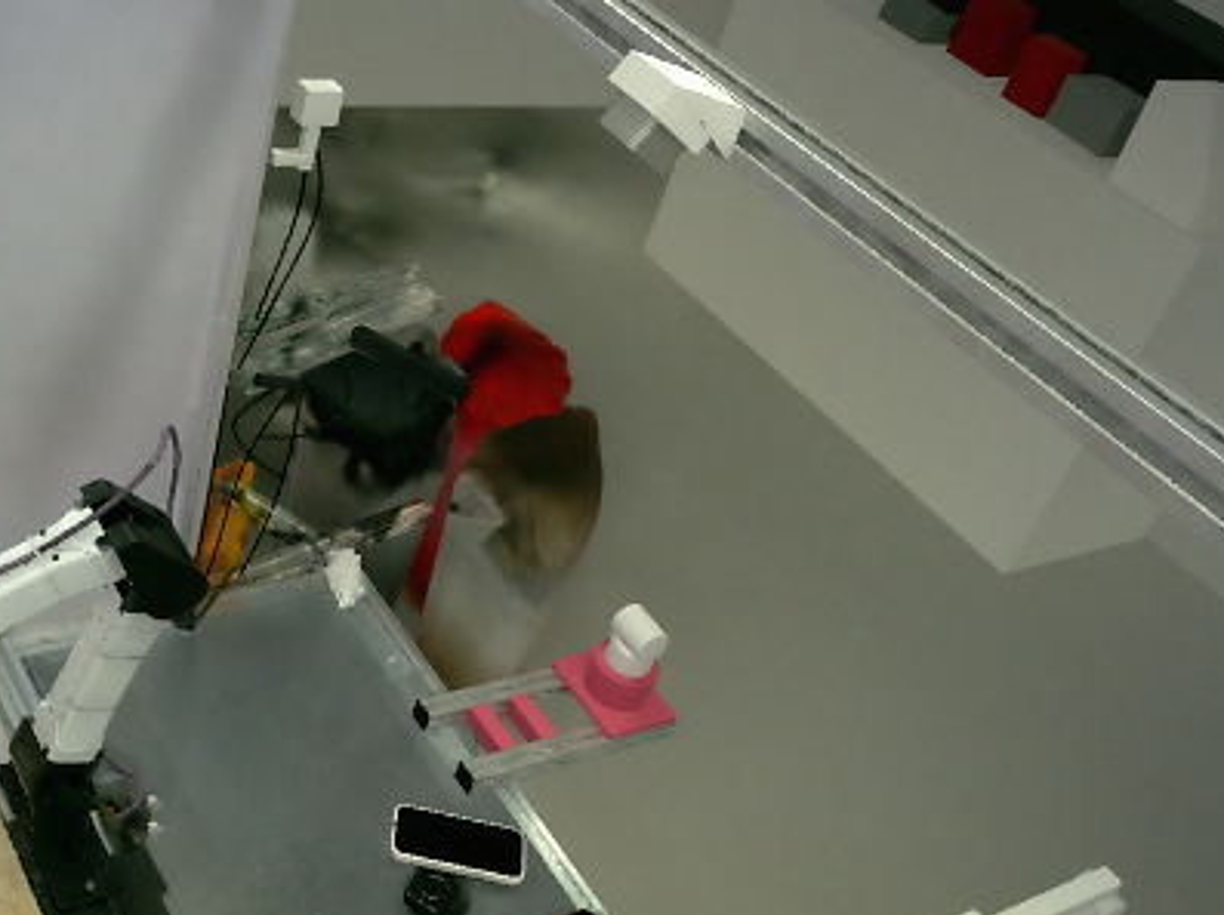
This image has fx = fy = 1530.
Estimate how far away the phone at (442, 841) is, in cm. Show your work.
Physical size ≈ 15.0 cm
Edges: (391, 830), (523, 859)
Size in the image = √((523 - 391)² + (859 - 830)²) = 135 px
Depth = focal length × physical size / size in the image = 1530 × 15.0 / 135 = 170.0 cm
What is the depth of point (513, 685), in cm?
193.8
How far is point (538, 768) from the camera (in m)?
1.85
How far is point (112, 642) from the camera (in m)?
1.43
